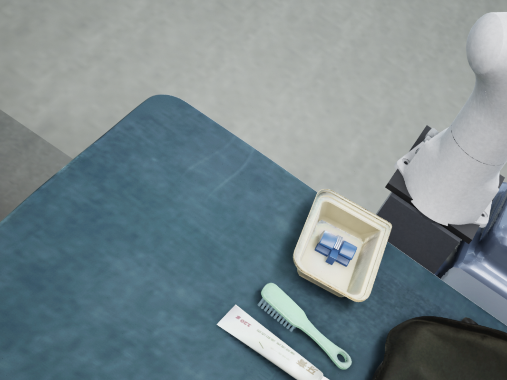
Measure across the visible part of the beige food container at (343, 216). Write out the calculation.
Real span ≈ 13.2 cm
Edges: (302, 230), (380, 261)
Span in pixels = √((380 − 302)² + (261 − 230)²) = 84 px
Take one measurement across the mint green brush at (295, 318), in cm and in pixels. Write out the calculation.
Real span ≈ 16.4 cm
Edges: (261, 291), (351, 361)
Span in pixels = √((351 − 261)² + (361 − 291)²) = 114 px
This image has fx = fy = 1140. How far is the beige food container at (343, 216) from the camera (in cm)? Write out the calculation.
Depth = focal length × real span / span in pixels = 1140 × 13.2 / 84 = 179.1 cm
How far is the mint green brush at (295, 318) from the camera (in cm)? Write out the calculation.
Depth = focal length × real span / span in pixels = 1140 × 16.4 / 114 = 164.0 cm
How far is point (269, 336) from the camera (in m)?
1.590
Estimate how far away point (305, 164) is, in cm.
303.7
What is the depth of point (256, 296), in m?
1.647
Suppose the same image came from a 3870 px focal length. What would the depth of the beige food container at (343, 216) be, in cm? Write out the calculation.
Depth = focal length × real span / span in pixels = 3870 × 13.2 / 84 = 608.1 cm
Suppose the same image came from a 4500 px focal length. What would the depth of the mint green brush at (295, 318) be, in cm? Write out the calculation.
Depth = focal length × real span / span in pixels = 4500 × 16.4 / 114 = 647.4 cm
